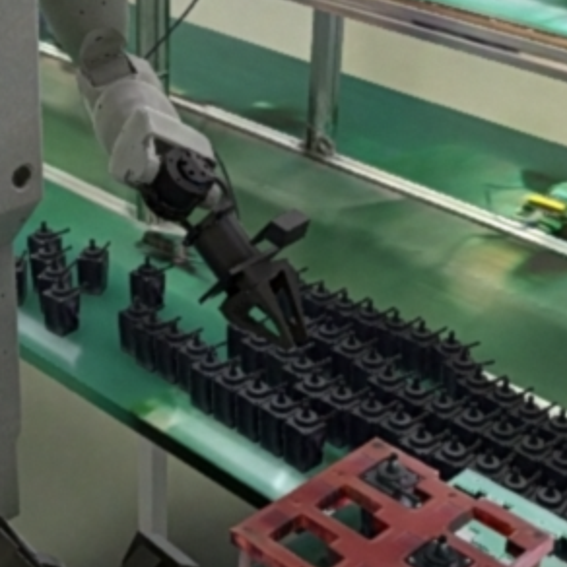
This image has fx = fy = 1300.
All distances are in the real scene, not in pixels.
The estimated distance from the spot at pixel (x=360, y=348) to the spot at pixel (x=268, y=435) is 0.20 m.
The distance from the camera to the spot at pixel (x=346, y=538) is 1.14 m.
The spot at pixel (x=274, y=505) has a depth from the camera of 1.18 m.
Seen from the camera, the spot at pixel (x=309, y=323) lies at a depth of 1.86 m.
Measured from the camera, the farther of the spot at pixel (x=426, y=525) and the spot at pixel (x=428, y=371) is the spot at pixel (x=428, y=371).
